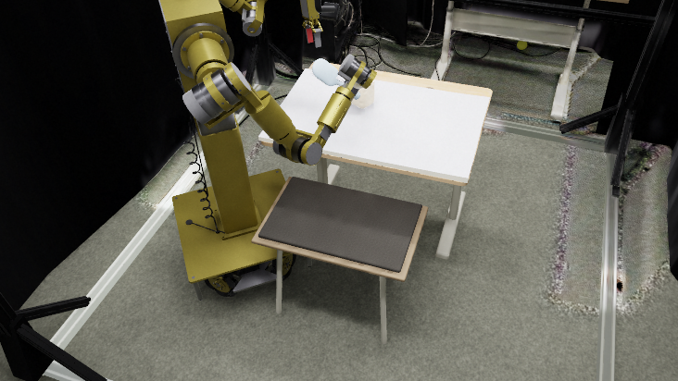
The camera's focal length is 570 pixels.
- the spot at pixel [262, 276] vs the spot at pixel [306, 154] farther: the spot at pixel [262, 276]
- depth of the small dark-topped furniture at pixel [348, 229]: 213 cm
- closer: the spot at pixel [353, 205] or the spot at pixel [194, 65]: the spot at pixel [194, 65]
